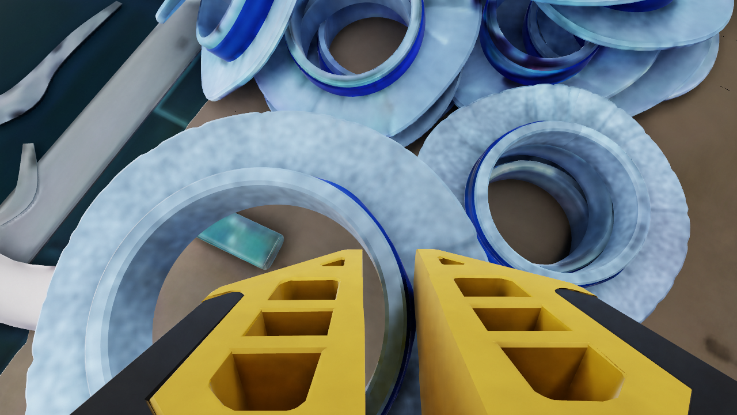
please estimate depth for the spot at pixel 492,56
Tell me briefly. Answer: Roughly 21.5 cm.
Work out how far the spot at pixel 348,91 is from the camera's viewpoint. Tell me briefly. Answer: About 19.5 cm from the camera.
How far does the spot at pixel 97,295 sit from the spot at pixel 348,91? Answer in a sentence. Answer: I get 15.1 cm.
Estimate the camera's range to the spot at pixel 97,295. Answer in a sentence. Answer: The spot at pixel 97,295 sits about 8.4 cm away.
